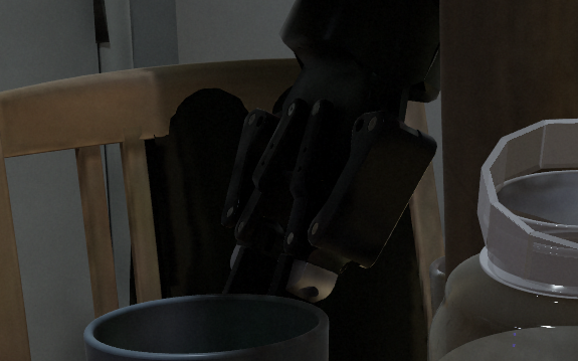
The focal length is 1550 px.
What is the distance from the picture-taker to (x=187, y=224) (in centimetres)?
145.7

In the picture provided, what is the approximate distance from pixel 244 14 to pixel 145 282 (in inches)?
28.52

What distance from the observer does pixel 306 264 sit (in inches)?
24.67

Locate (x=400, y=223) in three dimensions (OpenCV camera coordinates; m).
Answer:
(0.110, 0.043, 1.528)

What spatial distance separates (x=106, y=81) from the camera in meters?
1.421

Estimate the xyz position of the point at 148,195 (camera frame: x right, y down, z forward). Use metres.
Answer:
(-0.130, 0.014, 1.442)

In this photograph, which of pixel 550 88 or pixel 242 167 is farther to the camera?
pixel 242 167

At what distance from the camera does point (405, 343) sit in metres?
1.521

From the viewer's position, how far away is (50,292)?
217.6 cm

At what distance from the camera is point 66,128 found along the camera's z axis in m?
1.386

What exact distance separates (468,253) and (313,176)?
169mm

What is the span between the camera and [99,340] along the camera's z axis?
572 mm

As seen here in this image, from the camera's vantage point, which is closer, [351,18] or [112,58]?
[351,18]

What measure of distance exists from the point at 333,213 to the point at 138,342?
91 mm

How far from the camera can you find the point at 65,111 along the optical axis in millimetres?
1387

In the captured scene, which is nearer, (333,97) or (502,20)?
(502,20)

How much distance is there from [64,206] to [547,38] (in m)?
1.757
